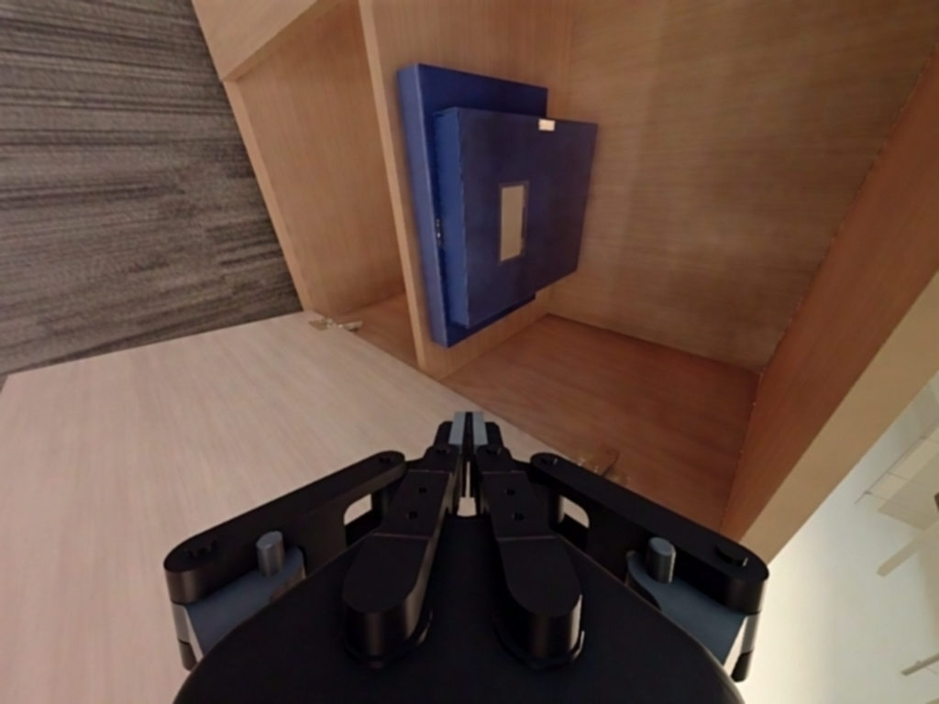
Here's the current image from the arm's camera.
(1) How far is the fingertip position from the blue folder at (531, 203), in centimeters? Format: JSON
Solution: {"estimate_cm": 38.5}
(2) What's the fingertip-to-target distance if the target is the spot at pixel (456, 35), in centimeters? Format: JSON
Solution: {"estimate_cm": 44.9}
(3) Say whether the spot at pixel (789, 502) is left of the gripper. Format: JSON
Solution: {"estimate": false}
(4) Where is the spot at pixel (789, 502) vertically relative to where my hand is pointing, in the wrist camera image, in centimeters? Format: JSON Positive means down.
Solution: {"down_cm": 5.8}
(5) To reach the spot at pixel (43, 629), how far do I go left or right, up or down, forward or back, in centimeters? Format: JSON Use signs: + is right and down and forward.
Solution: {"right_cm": -27.3, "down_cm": 14.5, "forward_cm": 2.4}
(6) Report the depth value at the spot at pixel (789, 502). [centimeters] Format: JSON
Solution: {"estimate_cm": 18.9}
